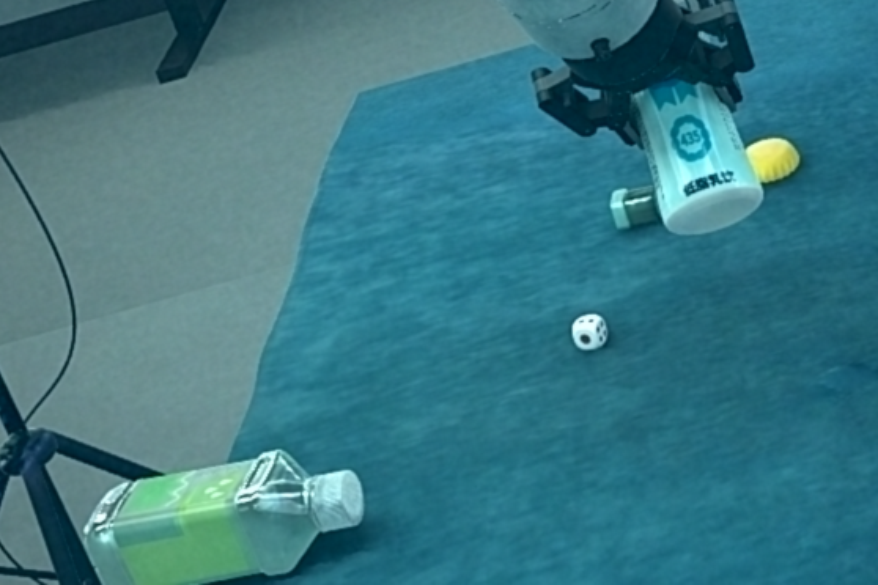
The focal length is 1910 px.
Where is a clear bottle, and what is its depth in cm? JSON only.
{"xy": [199, 533], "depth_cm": 110.5}
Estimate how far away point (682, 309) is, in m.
1.292
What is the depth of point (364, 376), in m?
1.324
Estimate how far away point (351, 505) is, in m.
1.113
